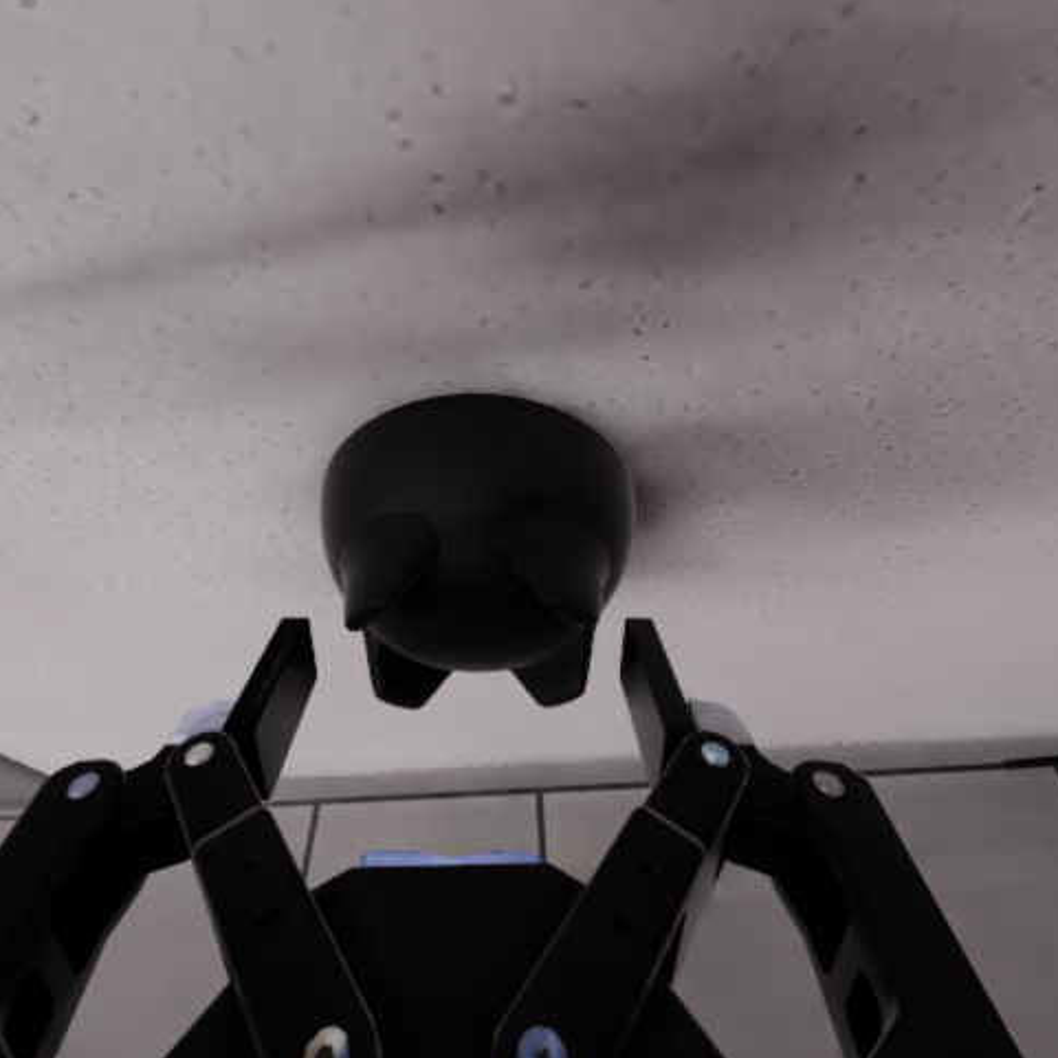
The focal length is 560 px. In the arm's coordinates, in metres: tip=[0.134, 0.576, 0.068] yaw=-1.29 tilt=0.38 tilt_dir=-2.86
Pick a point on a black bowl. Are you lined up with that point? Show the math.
Black bowl: pixel (421, 498)
Going straight down, the gripper lands at: (468, 604)
Error right in the image ≈ -0.015 m
Error up in the image ≈ 0.025 m
Image right, in the arm's axes = (cos(yaw), sin(yaw)) = (cos(-1.29), sin(-1.29)) = (0.277, -0.961)
Image up, in the arm's axes = (-sin(yaw), cos(yaw)) = (0.961, 0.277)
Move = error right × image right + error up × image up = -0.015 × (0.277, -0.961) + 0.025 × (0.961, 0.277) = (0.020, 0.021) m
Goal = tip + move = (0.134, 0.576) + (0.020, 0.021) = (0.154, 0.597) m
Distance to move = √(0.020² + 0.021²) = 0.029 m
Lined up (within 0.02 m)? 0.029 ≥ 0.02, so no
